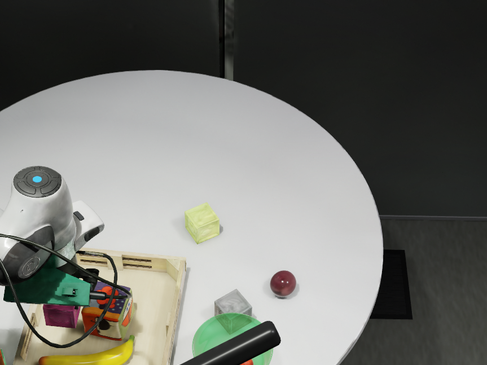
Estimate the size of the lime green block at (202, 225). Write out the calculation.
True size ≈ 7.4 cm
Opposite edges: (195, 207), (209, 239)
Size in pixels = √((209 − 195)² + (239 − 207)²) = 35 px
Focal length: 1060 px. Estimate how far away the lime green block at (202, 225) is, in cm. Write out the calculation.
Depth = focal length × true size / size in pixels = 1060 × 7.4 / 35 = 224.1 cm
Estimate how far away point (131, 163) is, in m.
2.355
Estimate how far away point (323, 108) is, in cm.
287.5
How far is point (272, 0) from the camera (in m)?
2.581
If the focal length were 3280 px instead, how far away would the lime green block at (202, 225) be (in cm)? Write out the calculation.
Depth = focal length × true size / size in pixels = 3280 × 7.4 / 35 = 693.5 cm
